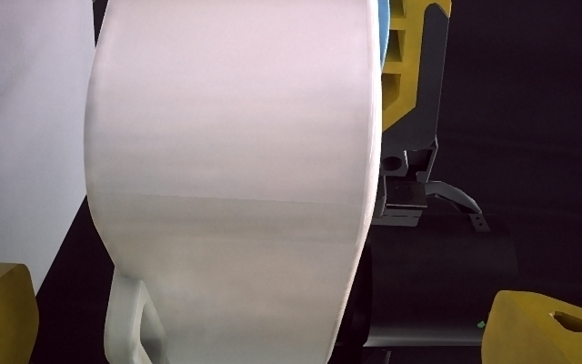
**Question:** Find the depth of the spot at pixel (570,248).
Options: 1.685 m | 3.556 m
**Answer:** 1.685 m

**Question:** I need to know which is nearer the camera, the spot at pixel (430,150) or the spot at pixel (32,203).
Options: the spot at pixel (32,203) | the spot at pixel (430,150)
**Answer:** the spot at pixel (430,150)

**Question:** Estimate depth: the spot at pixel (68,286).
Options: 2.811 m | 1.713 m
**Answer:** 1.713 m

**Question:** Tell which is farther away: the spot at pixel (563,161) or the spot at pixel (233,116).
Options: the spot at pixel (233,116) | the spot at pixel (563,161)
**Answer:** the spot at pixel (563,161)

